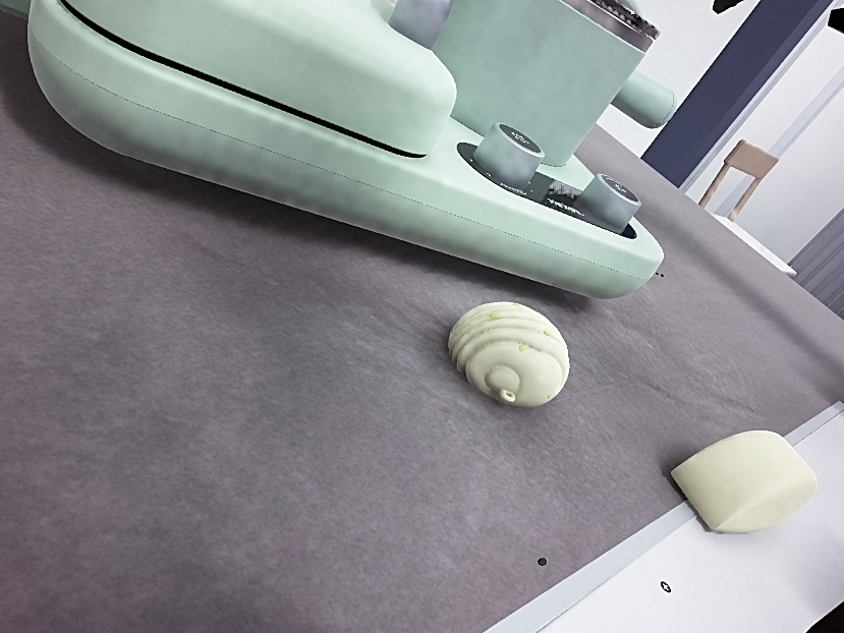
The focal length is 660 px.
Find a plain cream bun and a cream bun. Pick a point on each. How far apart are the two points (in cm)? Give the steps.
Plain cream bun: pixel (731, 467), depth ≈ 30.5 cm
Cream bun: pixel (506, 360), depth ≈ 29.1 cm
Difference in the image plane ≈ 11.7 cm
Depth difference = 30.5 - 29.1 = 1.4 cm
Total distance = √(difference in the image plane² + depth difference²) = √(11.7² + 1.4²) = 11.8 cm
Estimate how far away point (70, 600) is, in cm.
14.9
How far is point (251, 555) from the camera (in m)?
0.180
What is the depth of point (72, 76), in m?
0.238
